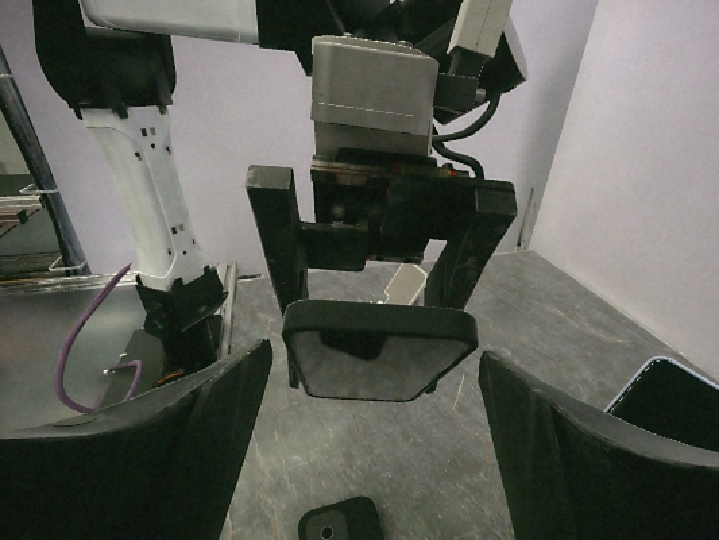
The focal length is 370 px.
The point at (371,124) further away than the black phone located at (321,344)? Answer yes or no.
No
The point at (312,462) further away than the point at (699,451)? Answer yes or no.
Yes
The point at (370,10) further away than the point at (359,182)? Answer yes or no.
Yes
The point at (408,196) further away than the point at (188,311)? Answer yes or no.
No
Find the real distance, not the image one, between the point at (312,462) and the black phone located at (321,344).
33.3cm
